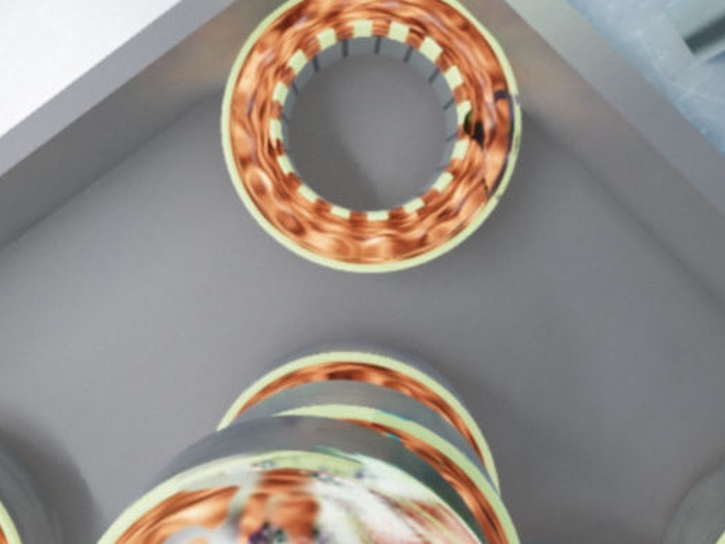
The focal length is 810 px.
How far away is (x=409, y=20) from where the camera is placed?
0.956 feet

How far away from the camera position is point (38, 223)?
0.352 meters

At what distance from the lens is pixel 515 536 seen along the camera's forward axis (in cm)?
25.1

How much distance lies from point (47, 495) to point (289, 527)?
0.217 metres

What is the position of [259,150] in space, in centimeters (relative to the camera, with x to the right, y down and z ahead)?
(-3.9, -4.5, 29.2)

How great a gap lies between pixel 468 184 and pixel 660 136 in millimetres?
65

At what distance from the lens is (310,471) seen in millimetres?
191

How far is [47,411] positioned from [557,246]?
23.6cm

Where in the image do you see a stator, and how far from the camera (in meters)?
(0, 505), 0.313 meters

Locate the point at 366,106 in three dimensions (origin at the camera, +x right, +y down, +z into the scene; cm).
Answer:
(0.1, -7.3, 34.9)

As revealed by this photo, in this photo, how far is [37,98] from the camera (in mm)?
361

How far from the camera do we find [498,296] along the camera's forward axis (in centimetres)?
35.5

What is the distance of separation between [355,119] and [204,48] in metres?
0.086

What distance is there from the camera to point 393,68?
0.348 meters

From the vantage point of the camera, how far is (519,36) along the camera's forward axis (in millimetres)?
277
